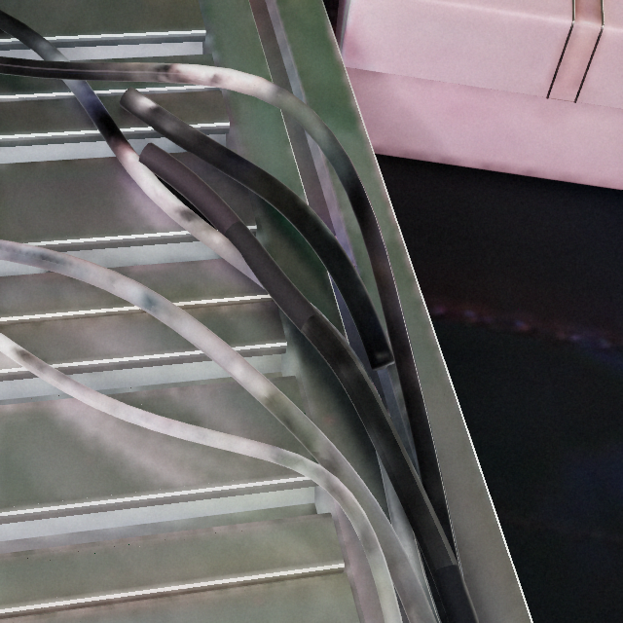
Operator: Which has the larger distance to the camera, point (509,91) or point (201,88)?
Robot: point (509,91)
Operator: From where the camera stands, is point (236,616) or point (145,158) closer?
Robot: point (236,616)
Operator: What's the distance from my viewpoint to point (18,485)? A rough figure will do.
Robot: 13 inches
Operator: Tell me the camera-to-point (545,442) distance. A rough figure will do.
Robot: 18 inches
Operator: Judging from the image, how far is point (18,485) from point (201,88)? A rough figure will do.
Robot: 6 inches
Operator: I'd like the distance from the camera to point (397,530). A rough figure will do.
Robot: 13 inches
